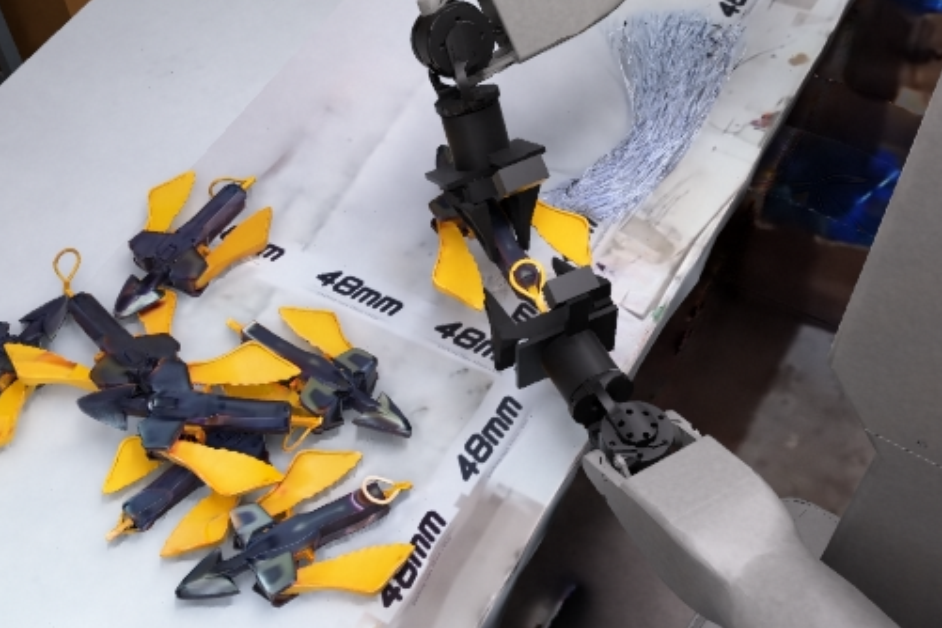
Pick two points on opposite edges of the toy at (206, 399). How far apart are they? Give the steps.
Physical size ≈ 14.6 cm
Opposite edges: (167, 460), (244, 342)
Size in the image = √((244 - 167)² + (460 - 342)²) = 141 px
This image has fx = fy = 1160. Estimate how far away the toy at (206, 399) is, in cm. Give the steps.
Depth = focal length · physical size / size in the image = 1160 · 14.6 / 141 = 120.1 cm
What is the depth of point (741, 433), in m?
1.946
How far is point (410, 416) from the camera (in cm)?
118.0
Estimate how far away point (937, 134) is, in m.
0.673
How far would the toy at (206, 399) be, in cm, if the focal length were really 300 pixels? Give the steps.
Depth = focal length · physical size / size in the image = 300 · 14.6 / 141 = 31.1 cm
